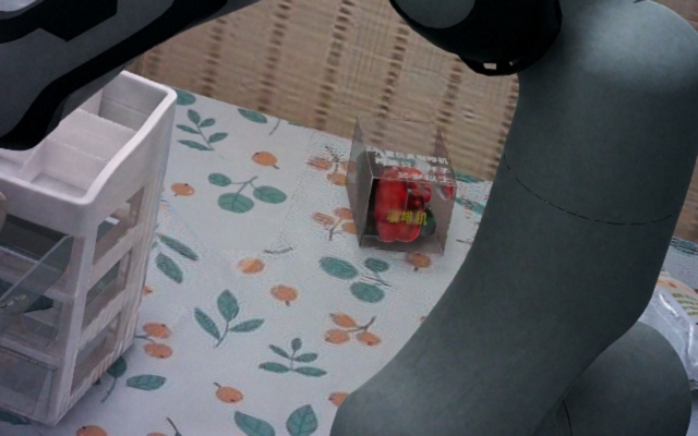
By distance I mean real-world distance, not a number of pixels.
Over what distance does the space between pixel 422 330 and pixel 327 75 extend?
49.79 inches

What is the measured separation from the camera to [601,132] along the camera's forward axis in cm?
147.1

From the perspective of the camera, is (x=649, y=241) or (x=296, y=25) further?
(x=296, y=25)

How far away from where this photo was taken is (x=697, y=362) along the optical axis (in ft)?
7.626

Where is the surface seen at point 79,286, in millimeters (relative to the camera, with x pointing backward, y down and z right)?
(-2050, 53, -210)

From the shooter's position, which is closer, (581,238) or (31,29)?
(581,238)

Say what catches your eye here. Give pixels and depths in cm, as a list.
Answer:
- clear box (419, 192): 240.0 cm

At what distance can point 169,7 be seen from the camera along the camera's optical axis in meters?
1.601

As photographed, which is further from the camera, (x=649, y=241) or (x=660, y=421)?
(x=660, y=421)

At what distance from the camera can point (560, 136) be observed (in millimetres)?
1483

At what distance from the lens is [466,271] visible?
1.572 meters

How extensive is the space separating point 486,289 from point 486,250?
2.3 cm

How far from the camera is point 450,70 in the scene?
9.107 ft

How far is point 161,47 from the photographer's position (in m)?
2.891

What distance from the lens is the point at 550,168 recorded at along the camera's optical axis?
1.493 metres

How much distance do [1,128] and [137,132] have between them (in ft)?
1.248

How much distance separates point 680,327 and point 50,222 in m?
0.623

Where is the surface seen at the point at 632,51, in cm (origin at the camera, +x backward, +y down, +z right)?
(-146.2, -9.2, 15.7)
